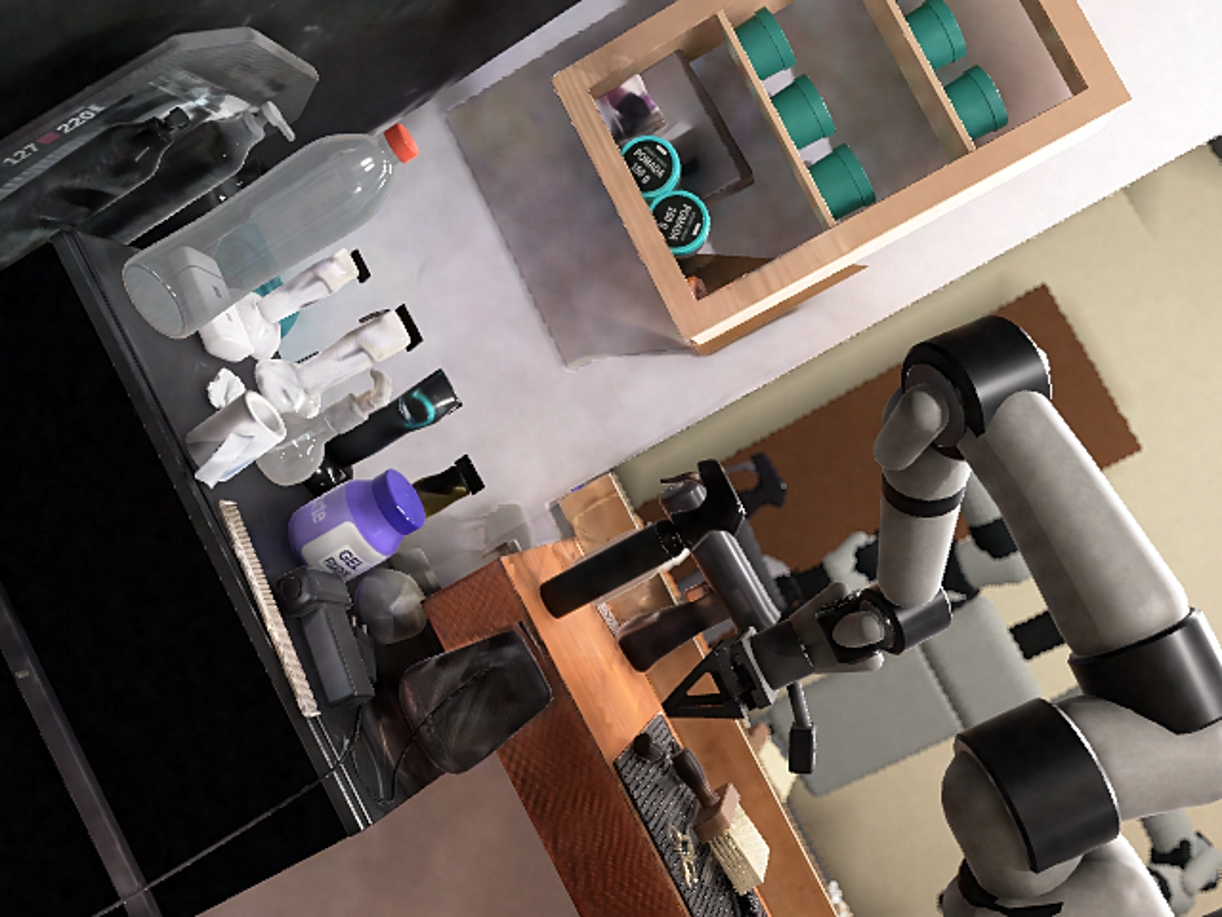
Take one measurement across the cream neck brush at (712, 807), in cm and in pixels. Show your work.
Real size ≈ 15.7 cm
Endpoints: (680, 749), (756, 886)
Size in the image = √((756 - 680)² + (886 - 749)²) = 157 px
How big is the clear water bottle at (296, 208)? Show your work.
Real size ≈ 28.7 cm
Endpoints: (137, 310), (391, 149)
Size in the image = √((391 - 137)² + (310 - 149)²) = 301 px
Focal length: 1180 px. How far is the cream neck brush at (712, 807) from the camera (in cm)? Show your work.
Depth = focal length · real size / size in the image = 1180 · 15.7 / 157 = 118.0 cm
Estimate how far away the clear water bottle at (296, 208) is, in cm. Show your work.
Depth = focal length · real size / size in the image = 1180 · 28.7 / 301 = 112.5 cm
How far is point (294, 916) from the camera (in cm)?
153.5
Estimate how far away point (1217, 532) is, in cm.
127.6
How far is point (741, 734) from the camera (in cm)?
138.9
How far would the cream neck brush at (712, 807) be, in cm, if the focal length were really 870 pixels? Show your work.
Depth = focal length · real size / size in the image = 870 · 15.7 / 157 = 87.0 cm
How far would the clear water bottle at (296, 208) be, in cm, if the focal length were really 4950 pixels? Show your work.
Depth = focal length · real size / size in the image = 4950 · 28.7 / 301 = 472.0 cm
